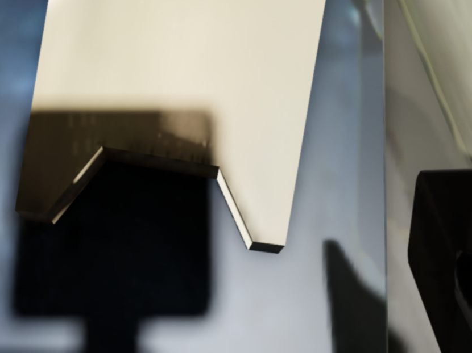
Determine the axial distance between the fingertips and point (69, 183). Measure in m.
=> 0.041 metres
What lateral offset separates the pale wooden side panel at (199, 66) from the gripper's fingertips? Measure in m.
=> Right: 0.010 metres
How far is the pale wooden side panel at (199, 66) in front of your fingers, counting only the direction they point? Measure in m.
=> 0.059 metres
